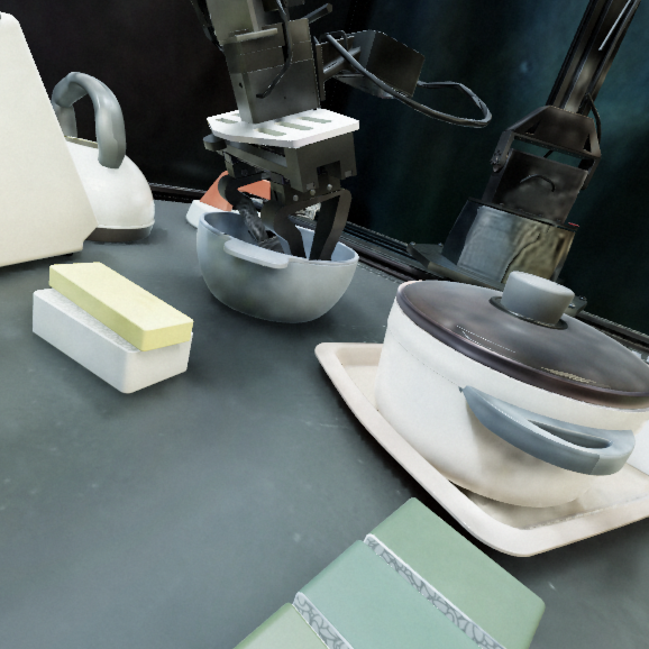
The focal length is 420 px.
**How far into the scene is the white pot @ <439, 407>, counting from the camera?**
166 mm

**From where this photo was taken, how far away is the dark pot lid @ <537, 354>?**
153 mm

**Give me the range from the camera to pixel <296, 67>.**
249 mm

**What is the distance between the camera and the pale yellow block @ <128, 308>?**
179 mm

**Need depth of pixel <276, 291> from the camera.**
268 mm

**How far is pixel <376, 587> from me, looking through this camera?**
86 mm

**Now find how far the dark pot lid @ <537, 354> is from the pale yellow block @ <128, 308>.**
164 mm

